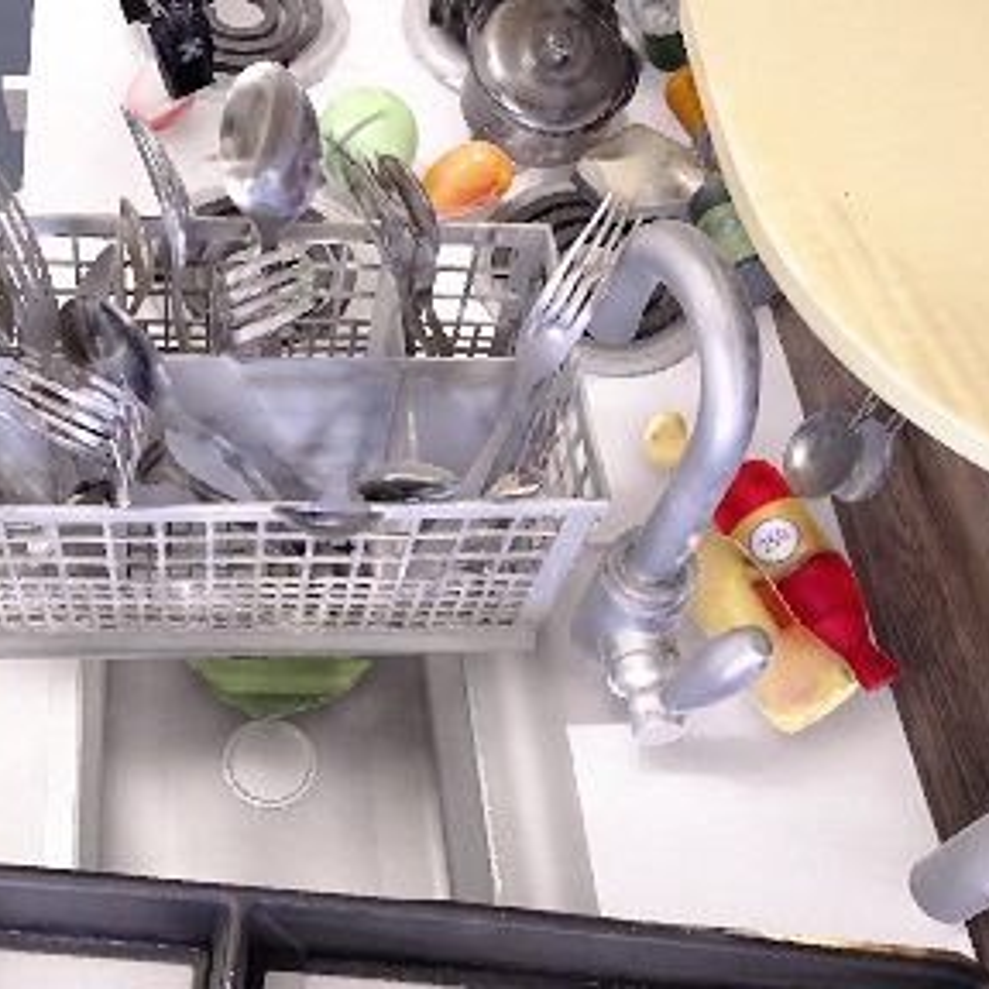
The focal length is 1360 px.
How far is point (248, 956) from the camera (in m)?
0.493
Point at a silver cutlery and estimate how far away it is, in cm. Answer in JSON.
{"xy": [218, 297], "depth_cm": 47.2}
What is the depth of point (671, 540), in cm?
49.7
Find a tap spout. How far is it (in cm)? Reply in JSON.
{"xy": [733, 379], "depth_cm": 43.8}
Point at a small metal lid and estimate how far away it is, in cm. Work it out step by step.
Position in the image: (544, 53)
Endpoints: (473, 61), (628, 61)
Span in pixels = 628 - 473 = 155 px
Actual span ~ 8.0 cm
Depth = focal length * actual span / span in pixels = 1360 * 8.0 / 155 = 70.2 cm
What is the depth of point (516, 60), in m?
0.694
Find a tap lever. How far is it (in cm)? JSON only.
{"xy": [712, 678], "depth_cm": 49.1}
